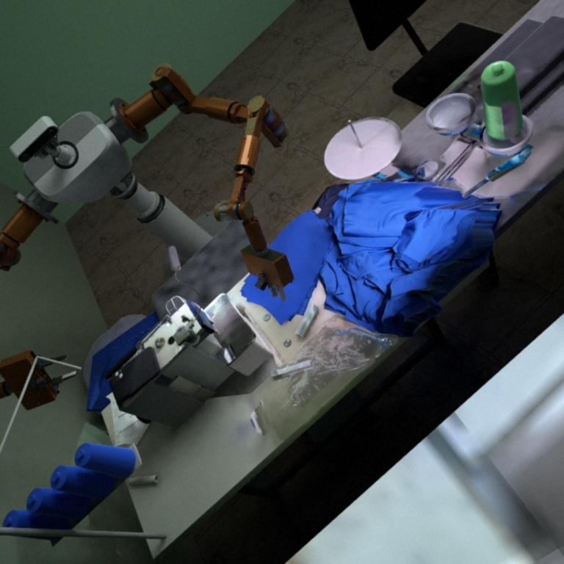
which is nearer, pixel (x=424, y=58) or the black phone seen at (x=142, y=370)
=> black phone seen at (x=142, y=370)
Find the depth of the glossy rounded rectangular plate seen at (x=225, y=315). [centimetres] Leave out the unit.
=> 140
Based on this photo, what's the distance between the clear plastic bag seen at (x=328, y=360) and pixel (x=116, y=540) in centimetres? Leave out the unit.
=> 112
